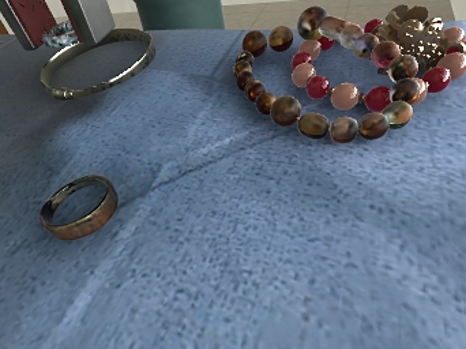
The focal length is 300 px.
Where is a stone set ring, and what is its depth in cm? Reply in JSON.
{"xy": [60, 29], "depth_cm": 13.0}
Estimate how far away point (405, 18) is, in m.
0.103
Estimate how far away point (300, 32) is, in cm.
11.7
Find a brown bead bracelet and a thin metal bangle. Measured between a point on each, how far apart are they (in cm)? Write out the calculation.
Brown bead bracelet: at (363, 42), depth ≈ 9.5 cm
Thin metal bangle: at (126, 75), depth ≈ 13.2 cm
Difference in the image plane ≈ 8.5 cm
Depth difference = 13.2 - 9.5 = 3.7 cm
Straight-line distance = sqrt(difference in the image plane^2 + depth difference^2) = sqrt(8.5^2 + 3.7^2) = 9.3 cm
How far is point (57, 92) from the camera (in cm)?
13.2
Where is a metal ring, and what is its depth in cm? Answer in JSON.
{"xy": [104, 206], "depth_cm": 8.0}
